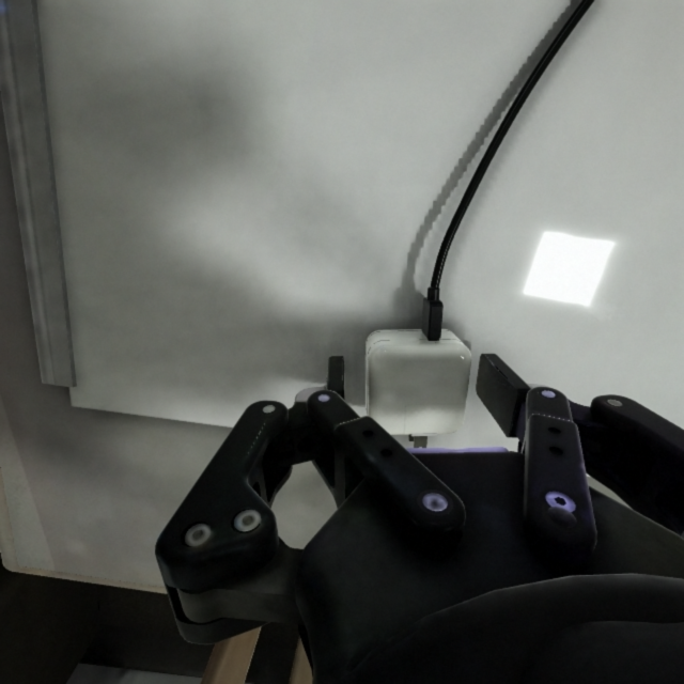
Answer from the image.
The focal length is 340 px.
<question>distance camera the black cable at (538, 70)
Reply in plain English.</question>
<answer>The distance between the lens and the black cable at (538, 70) is 0.128 m.</answer>
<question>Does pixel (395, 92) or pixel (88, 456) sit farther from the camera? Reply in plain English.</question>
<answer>Looking at pixel (395, 92) and pixel (88, 456), the one further back is pixel (88, 456).</answer>
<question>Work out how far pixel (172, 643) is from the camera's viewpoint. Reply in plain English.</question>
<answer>Looking through the camera, pixel (172, 643) is about 1.403 m away.</answer>
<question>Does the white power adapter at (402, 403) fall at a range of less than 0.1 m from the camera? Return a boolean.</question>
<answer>False</answer>
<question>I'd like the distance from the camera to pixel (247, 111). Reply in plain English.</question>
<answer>The camera's distance to pixel (247, 111) comes out to 0.138 m.</answer>
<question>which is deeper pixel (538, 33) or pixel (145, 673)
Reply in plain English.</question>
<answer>Comparing pixel (538, 33) with pixel (145, 673), the object at greater depth is pixel (145, 673).</answer>
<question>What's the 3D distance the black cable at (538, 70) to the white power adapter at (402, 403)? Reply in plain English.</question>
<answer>A string stretched from the black cable at (538, 70) to the white power adapter at (402, 403) would measure 0.139 m.</answer>
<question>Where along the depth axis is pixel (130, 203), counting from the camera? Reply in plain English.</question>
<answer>Along the camera's viewing axis, pixel (130, 203) is 0.149 m out.</answer>
